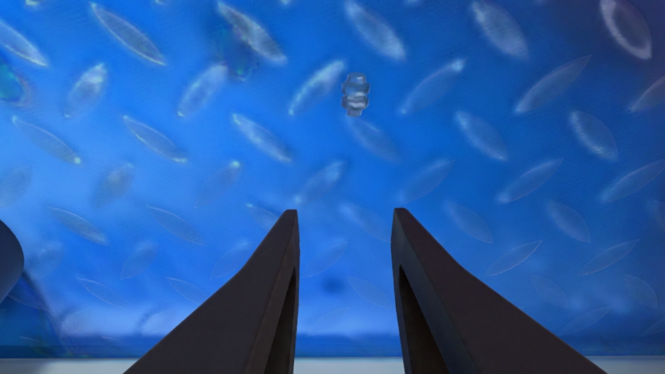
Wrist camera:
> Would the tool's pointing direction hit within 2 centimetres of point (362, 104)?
Yes
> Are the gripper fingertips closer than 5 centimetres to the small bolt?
No
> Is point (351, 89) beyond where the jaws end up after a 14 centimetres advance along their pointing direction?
No
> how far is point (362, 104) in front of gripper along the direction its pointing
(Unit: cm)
Something like 6.3 centimetres.
